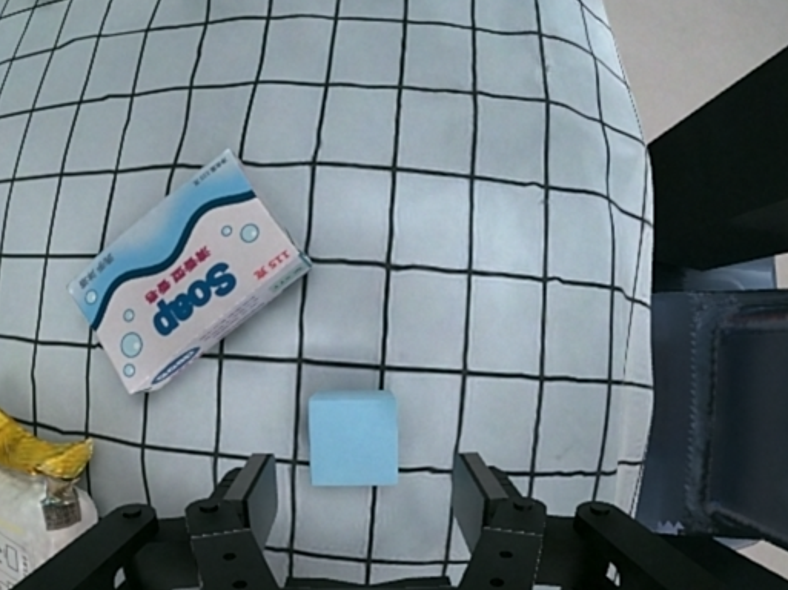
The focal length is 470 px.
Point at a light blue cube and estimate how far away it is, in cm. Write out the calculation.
Position in the image: (350, 421)
Opposite edges: (308, 437), (397, 437)
Apparent span = 397 - 308 = 89 px
Physical span ~ 3.5 cm
Distance = focal length * physical span / apparent span = 470 * 3.5 / 89 = 18.5 cm
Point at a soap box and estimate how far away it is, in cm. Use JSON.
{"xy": [166, 295], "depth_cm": 18.3}
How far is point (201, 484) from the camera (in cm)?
21.4
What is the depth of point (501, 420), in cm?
21.8
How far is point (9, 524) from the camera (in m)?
0.165
